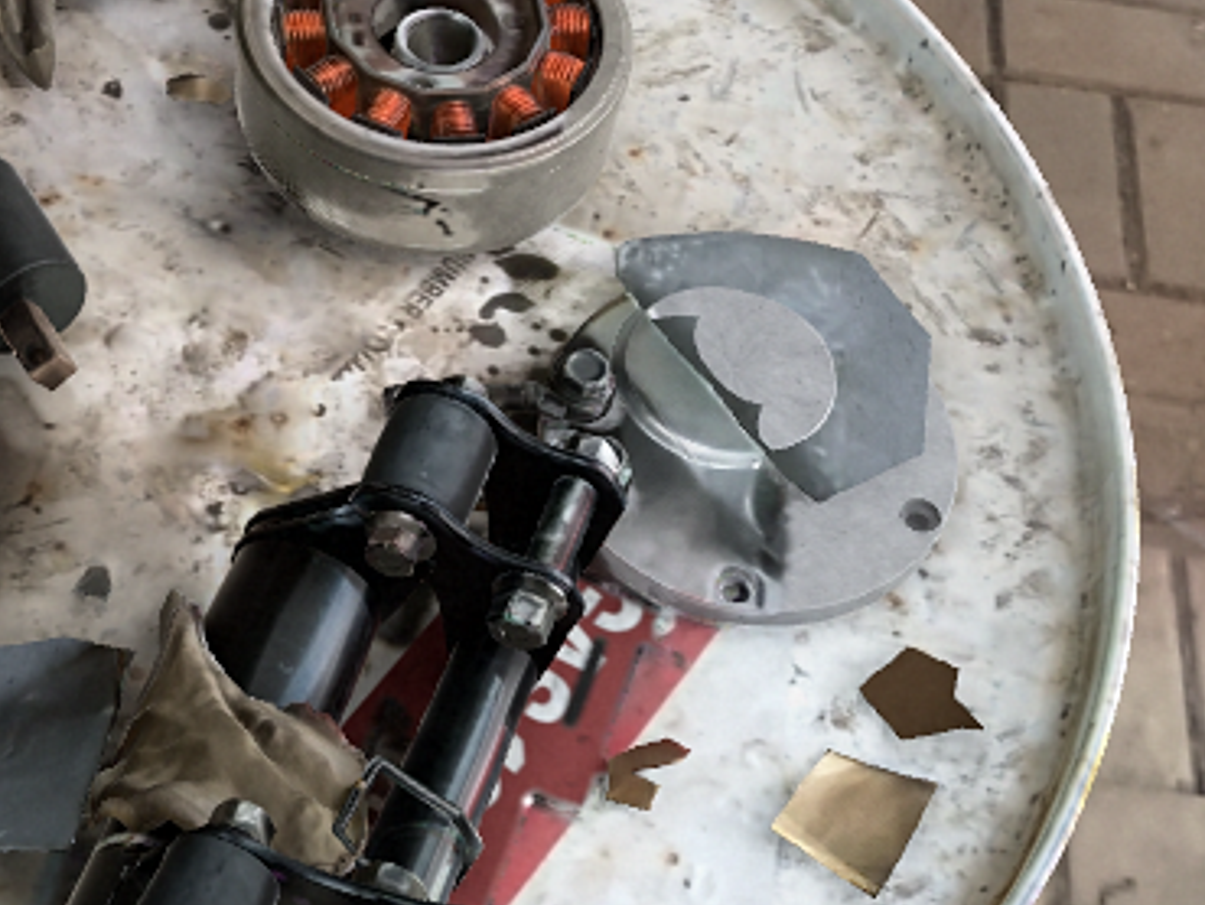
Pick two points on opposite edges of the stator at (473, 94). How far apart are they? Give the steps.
Real span ≈ 11.1 cm
Edges: (237, 94), (625, 94)
Apparent span = 625 - 237 = 388 px
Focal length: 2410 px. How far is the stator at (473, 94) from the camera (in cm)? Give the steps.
Distance from the camera = focal length × real span / apparent span = 2410 × 11.1 / 388 = 68.9 cm
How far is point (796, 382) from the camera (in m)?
0.685
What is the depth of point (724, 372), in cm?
68.4
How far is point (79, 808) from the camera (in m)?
0.568
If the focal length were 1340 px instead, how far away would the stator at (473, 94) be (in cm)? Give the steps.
Distance from the camera = focal length × real span / apparent span = 1340 × 11.1 / 388 = 38.3 cm
